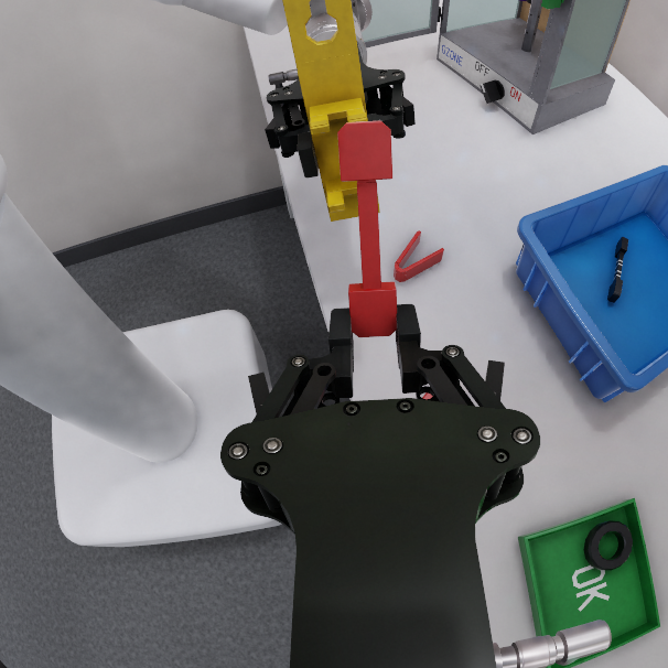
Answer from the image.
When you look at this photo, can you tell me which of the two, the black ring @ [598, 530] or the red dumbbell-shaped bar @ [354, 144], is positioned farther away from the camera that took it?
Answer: The black ring
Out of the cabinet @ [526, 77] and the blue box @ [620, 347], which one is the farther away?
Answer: The cabinet
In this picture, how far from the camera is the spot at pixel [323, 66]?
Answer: 17.9 cm
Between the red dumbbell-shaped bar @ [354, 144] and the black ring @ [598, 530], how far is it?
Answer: 33.7 cm
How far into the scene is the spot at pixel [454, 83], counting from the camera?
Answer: 54.9 cm
